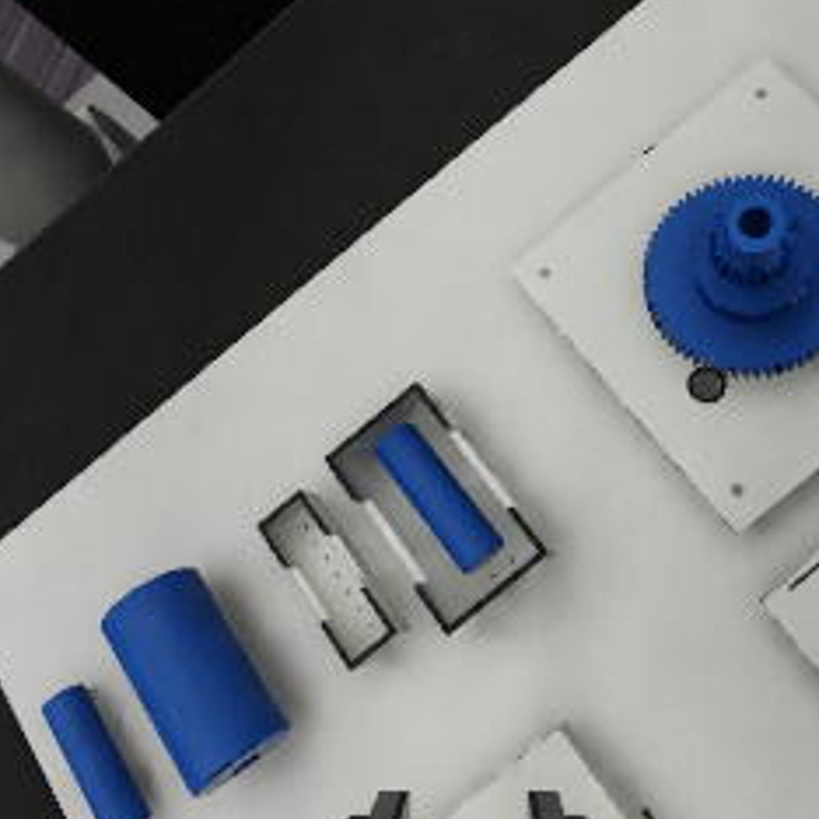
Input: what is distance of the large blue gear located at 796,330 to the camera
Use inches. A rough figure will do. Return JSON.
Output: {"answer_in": 9}
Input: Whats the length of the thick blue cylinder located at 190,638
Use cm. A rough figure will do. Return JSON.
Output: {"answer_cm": 6}
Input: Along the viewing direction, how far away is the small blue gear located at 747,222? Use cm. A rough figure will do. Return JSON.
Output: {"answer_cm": 22}
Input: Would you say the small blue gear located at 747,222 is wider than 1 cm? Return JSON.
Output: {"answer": true}
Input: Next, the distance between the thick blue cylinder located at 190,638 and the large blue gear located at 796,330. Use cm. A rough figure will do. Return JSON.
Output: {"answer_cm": 20}
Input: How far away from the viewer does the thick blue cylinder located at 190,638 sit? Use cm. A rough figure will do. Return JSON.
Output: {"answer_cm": 25}
